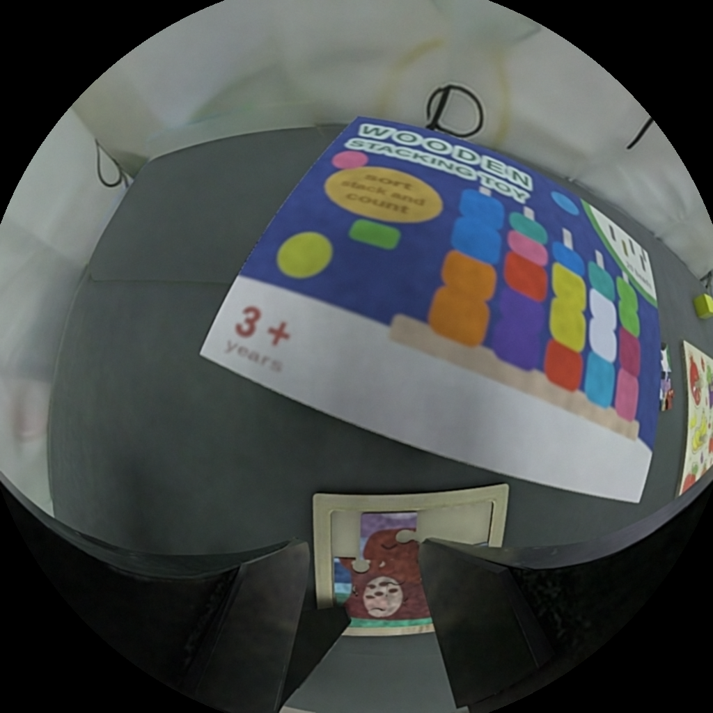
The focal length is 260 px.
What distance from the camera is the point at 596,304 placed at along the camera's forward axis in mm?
85

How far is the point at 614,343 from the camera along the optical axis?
0.264 feet

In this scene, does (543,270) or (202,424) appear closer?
(543,270)

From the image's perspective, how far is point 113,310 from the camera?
0.160 meters

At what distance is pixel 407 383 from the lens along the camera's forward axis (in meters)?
0.082

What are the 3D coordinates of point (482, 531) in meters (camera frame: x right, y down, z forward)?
(0.072, 0.100, 0.115)

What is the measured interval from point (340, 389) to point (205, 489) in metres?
0.122

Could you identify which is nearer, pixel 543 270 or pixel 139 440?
pixel 543 270

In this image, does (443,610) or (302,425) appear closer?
(443,610)

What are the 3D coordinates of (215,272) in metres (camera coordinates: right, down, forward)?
(-0.099, -0.059, 0.160)

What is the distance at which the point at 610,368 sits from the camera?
0.257 feet

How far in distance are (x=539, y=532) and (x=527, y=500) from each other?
0.030 m

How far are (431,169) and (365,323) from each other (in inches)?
3.49

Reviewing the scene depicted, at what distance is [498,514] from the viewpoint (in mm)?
115

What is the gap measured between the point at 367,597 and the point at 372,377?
0.136m

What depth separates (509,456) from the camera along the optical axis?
0.075 meters

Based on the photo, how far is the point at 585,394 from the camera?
0.077 m

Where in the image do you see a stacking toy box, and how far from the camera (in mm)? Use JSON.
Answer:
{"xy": [521, 329], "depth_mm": 84}
